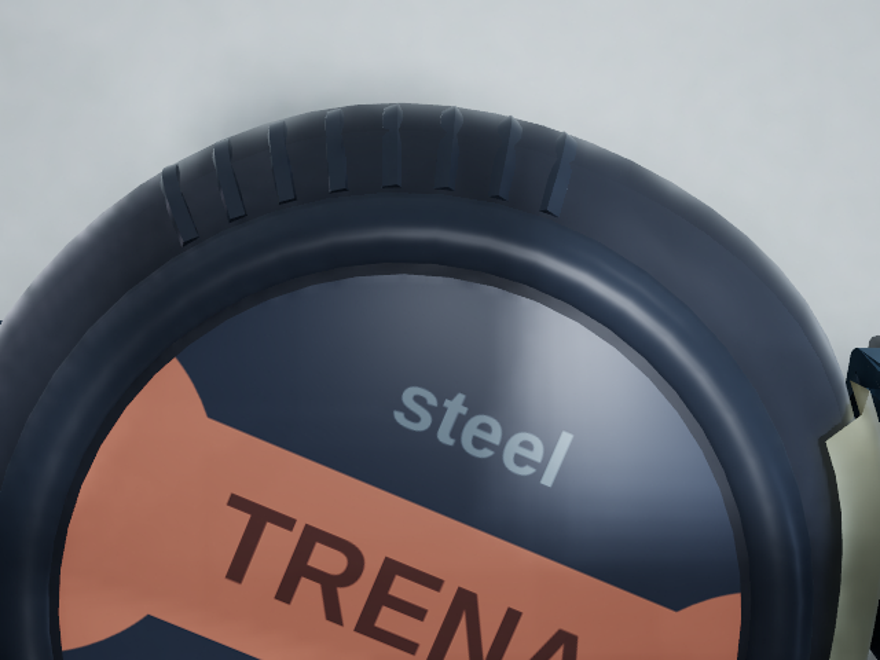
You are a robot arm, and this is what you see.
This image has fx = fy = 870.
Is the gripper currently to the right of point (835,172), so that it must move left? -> No.
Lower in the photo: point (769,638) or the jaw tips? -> Point (769,638).
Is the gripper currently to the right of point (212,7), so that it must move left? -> Yes.
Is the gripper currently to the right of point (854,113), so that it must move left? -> No.
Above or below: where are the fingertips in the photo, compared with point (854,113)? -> Below.
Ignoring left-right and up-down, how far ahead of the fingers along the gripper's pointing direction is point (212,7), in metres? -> Approx. 0.045m.
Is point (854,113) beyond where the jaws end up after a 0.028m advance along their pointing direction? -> Yes.
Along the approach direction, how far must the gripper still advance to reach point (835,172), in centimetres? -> Approx. 4.1cm.
